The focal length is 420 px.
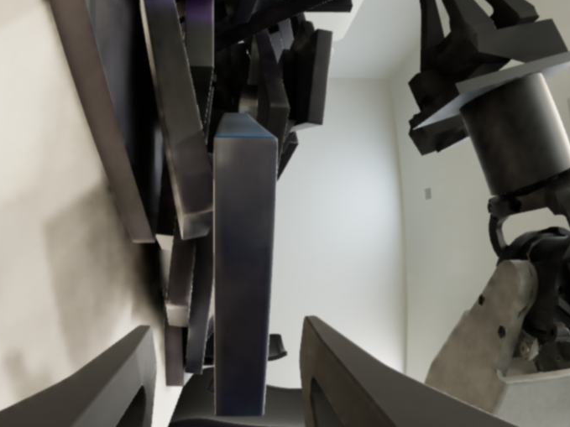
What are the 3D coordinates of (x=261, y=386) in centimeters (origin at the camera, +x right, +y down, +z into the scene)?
(-0.7, 5.7, 13.0)

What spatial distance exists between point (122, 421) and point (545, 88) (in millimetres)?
241

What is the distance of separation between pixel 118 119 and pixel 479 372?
0.803 ft

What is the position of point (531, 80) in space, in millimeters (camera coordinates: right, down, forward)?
(135, -69, 191)

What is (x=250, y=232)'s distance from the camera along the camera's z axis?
11.5cm

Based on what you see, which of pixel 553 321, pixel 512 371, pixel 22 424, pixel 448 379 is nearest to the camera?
pixel 22 424

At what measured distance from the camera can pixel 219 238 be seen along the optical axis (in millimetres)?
114

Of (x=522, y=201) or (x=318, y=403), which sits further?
(x=522, y=201)

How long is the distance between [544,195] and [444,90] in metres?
0.085

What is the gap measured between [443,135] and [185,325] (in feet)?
0.837

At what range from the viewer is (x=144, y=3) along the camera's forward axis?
0.199 m

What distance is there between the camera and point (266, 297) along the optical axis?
12.1cm

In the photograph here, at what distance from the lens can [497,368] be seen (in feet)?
0.675

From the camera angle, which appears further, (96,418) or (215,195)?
(215,195)

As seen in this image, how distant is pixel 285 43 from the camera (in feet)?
1.895

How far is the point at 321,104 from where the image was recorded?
390 millimetres

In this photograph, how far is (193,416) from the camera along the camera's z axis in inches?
39.81

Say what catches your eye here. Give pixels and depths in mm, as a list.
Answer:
- flat black box [237,143]: 108 mm
